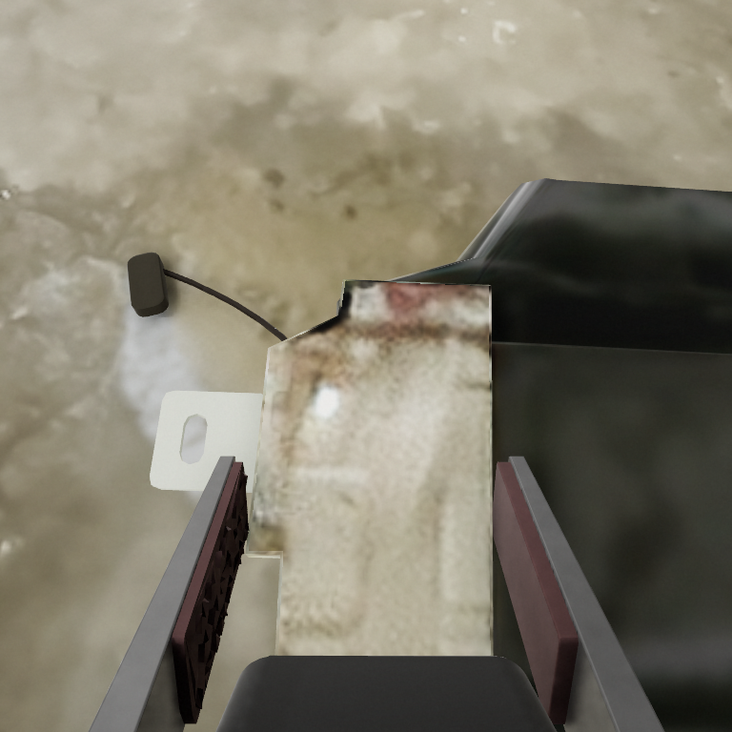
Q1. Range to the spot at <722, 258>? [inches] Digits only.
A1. 7.9

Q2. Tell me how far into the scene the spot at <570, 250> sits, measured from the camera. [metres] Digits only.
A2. 0.199

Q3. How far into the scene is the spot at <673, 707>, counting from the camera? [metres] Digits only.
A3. 0.152

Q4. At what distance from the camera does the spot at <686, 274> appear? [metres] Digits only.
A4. 0.198

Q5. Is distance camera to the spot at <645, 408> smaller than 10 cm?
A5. no

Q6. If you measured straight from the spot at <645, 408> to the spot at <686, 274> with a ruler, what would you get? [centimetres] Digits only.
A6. 5.2

